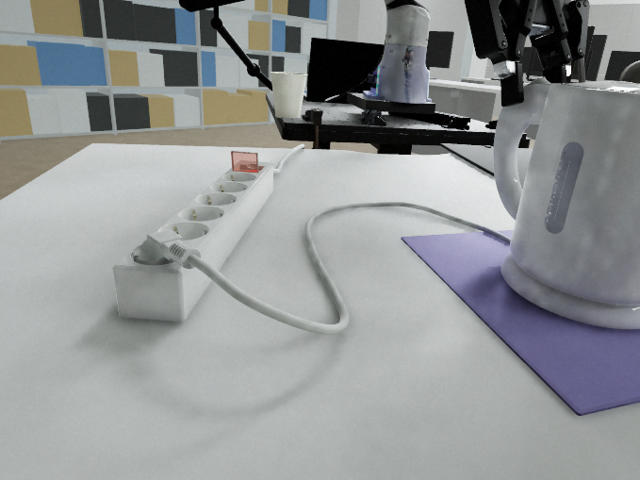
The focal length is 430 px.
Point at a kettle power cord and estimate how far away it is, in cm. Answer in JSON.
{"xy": [318, 262], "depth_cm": 39.6}
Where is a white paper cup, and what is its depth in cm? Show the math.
Position in the image: (285, 102)
Edge pixels: (288, 72), (288, 117)
Span in the image = 117 - 72 = 45 px
Real span ~ 10.6 cm
Distance = focal length * real span / span in the image = 430 * 10.6 / 45 = 101.3 cm
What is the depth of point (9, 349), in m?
0.268
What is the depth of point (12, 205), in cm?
48.8
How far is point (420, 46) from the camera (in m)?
1.096
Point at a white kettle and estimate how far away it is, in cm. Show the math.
Position in the image: (572, 236)
Edge pixels: (597, 301), (607, 81)
Span in the image = sqrt((607 - 597)**2 + (301 - 81)**2) = 220 px
Real span ~ 16.5 cm
Distance = focal length * real span / span in the image = 430 * 16.5 / 220 = 32.2 cm
